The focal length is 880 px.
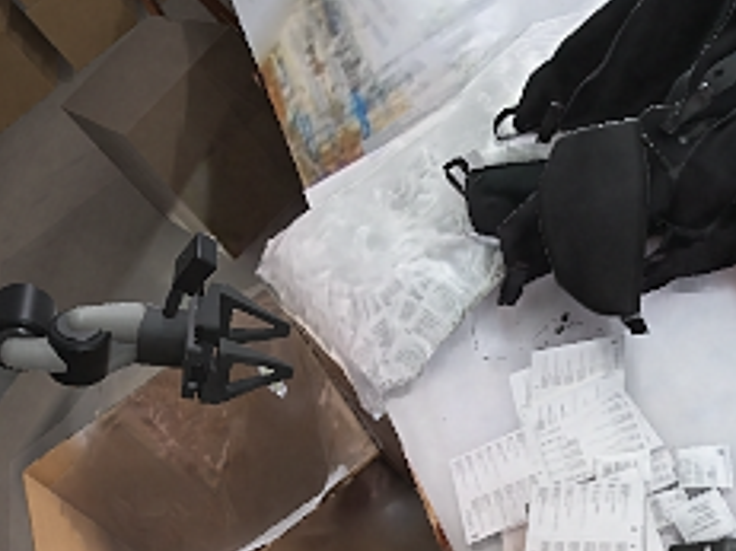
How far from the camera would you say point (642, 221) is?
0.88m

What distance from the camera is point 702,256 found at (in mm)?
888

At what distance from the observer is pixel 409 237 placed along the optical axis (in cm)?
108.3

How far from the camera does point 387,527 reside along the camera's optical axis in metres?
1.23

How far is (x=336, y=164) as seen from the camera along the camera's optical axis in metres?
1.41

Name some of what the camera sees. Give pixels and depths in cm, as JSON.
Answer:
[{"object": "black pouch", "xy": [600, 230], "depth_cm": 88.9}]

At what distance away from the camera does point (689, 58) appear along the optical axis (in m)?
0.98

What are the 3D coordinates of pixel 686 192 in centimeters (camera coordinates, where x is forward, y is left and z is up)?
(88.9, -28.7, 7.2)

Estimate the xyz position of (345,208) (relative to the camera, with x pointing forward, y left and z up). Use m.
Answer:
(1.199, 0.038, 0.085)

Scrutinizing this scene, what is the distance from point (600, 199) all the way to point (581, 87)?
20.7cm

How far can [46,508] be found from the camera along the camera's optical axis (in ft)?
5.00

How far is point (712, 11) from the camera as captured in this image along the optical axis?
98.9 cm
